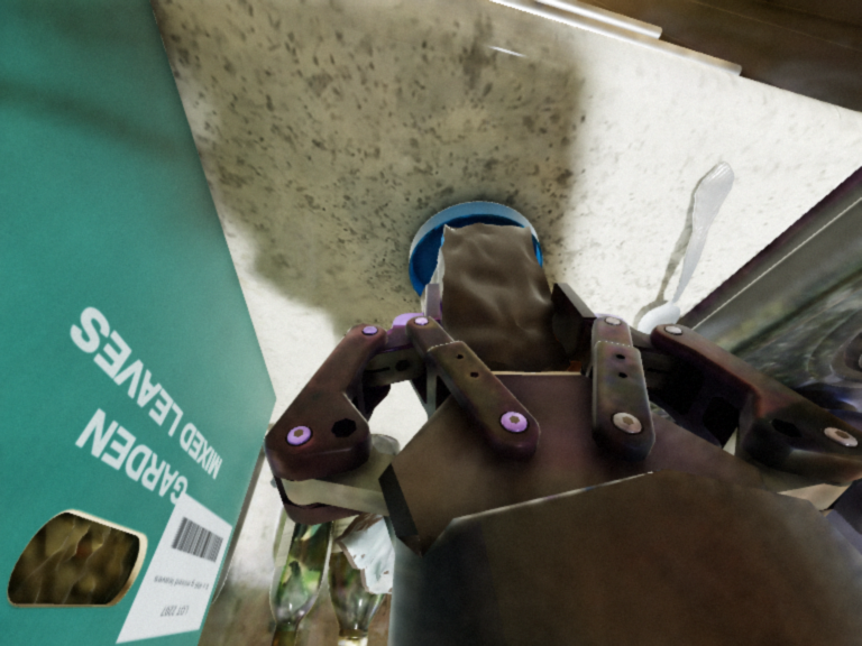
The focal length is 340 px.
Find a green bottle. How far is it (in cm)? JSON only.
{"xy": [293, 566], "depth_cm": 43.1}
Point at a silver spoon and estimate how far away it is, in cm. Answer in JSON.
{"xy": [706, 202], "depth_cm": 21.1}
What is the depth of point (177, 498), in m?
0.223
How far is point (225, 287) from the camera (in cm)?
25.0
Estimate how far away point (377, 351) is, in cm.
11.2
